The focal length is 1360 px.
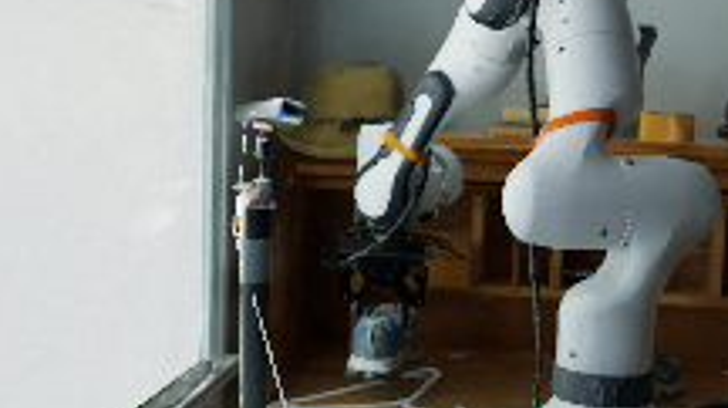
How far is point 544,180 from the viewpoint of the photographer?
1.52 m

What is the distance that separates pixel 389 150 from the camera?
1.94 m

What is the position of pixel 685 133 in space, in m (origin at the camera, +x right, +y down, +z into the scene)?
(0.535, -0.118, 2.263)

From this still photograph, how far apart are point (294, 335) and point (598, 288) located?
3.094ft

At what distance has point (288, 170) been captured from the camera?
2313mm

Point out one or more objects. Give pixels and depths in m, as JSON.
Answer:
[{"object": "grey blue shoe", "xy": [369, 355], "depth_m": 2.116}]

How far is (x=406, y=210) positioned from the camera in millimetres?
1929

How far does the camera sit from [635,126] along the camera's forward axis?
2.36m

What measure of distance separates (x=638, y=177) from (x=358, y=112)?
839 mm

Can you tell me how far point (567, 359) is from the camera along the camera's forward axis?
5.160ft

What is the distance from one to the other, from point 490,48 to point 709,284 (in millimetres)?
749

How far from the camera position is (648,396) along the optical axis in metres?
1.56

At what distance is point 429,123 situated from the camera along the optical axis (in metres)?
1.89

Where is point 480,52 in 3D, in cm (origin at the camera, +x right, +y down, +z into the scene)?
(15.9, -20.7, 185.3)
